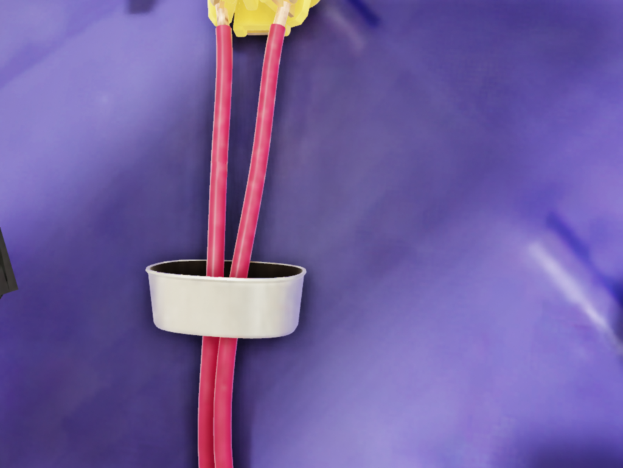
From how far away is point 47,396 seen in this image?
13.8 cm

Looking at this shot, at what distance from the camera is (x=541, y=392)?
12.3 centimetres

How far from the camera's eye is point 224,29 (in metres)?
0.13

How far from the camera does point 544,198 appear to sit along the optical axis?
132 mm

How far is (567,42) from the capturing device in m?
0.14

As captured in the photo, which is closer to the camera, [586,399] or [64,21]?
[586,399]

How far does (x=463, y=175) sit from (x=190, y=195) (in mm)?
70

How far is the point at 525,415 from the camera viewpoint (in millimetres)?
122

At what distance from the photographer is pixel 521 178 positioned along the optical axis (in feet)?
0.44

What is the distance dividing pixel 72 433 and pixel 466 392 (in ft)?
0.31

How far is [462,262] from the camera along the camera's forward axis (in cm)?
13.1

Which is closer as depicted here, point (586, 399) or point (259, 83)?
point (586, 399)

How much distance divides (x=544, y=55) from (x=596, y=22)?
0.02 meters

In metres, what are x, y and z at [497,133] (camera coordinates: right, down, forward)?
(0.046, -0.025, 0.137)

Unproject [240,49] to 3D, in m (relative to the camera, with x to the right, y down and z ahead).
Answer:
(-0.020, -0.051, 0.152)

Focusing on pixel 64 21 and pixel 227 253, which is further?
pixel 64 21
